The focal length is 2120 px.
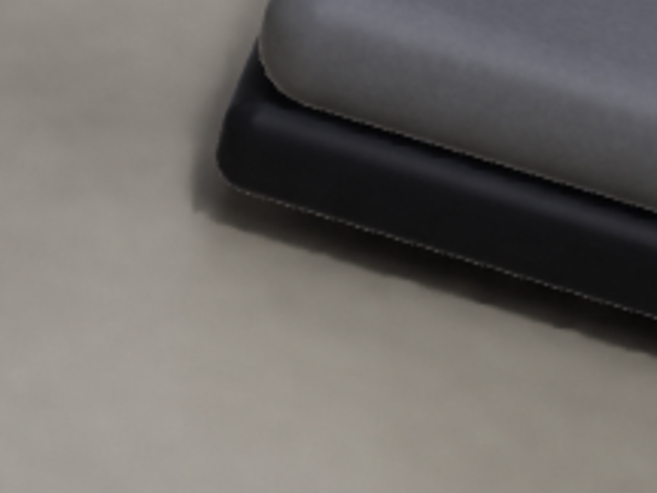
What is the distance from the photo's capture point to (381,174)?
128.7 centimetres

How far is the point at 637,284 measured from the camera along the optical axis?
1.30 meters

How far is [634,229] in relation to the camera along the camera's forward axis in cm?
128.5

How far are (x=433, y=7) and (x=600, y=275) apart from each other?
0.636 feet

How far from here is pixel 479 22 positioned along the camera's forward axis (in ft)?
4.12

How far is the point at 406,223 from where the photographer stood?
1303mm

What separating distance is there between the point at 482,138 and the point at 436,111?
32 mm

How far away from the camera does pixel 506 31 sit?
1.25 m

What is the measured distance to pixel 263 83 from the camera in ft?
4.29

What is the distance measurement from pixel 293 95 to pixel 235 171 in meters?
0.06

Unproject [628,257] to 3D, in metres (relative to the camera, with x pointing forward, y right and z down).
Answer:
(1.287, 0.180, 0.006)

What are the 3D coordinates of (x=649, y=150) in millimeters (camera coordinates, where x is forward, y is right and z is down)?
(1248, 187, -56)

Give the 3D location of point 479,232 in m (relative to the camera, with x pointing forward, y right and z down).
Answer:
(1.296, 0.091, -0.008)

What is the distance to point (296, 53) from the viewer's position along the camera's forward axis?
1.25m

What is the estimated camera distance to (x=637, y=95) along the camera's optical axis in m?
1.25
